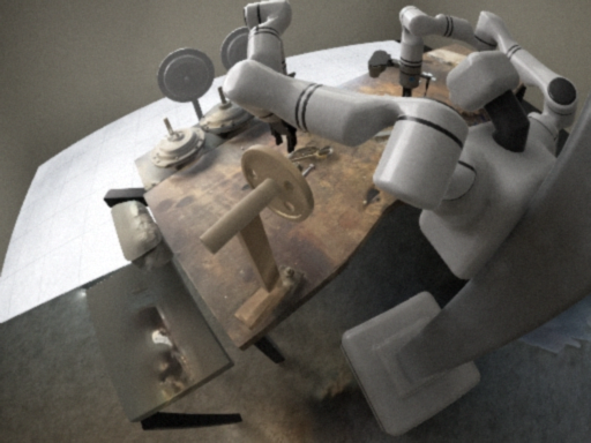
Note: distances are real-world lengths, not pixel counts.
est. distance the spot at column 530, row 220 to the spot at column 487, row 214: 70 mm
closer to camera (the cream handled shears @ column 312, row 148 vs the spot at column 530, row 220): the spot at column 530, row 220
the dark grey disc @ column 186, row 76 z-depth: 890 mm
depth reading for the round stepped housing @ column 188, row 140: 800 mm
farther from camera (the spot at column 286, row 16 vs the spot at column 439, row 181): the spot at column 286, row 16
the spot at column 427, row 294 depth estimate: 1203 mm
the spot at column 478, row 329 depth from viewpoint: 464 mm
